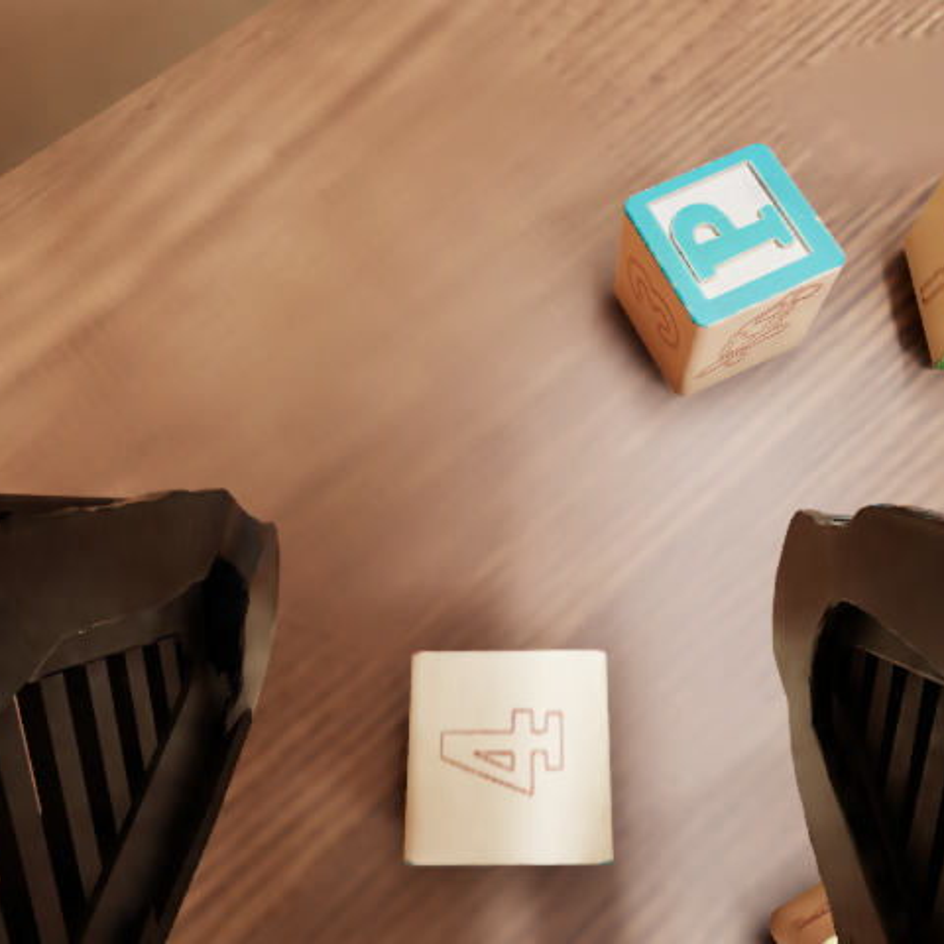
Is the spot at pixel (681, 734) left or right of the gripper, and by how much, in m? Should be 0.027m to the right.
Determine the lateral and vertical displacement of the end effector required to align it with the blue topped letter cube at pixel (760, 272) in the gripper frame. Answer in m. Aligning the claw with the blue topped letter cube at pixel (760, 272) in the gripper's frame takes 0.040m to the right and 0.019m up.
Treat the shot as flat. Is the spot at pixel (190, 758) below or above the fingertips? In the shot, the spot at pixel (190, 758) is below the fingertips.
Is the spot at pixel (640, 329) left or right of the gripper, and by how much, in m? Should be 0.023m to the right.
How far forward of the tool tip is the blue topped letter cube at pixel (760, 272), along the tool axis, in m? Around 0.081m to go.
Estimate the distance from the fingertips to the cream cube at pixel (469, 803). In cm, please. The fingertips are 5.7cm from the cream cube at pixel (469, 803).
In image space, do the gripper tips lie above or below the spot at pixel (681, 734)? In the photo, the gripper tips are above the spot at pixel (681, 734).
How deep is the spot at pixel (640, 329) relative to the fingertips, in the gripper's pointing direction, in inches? 4.1in from the fingertips.
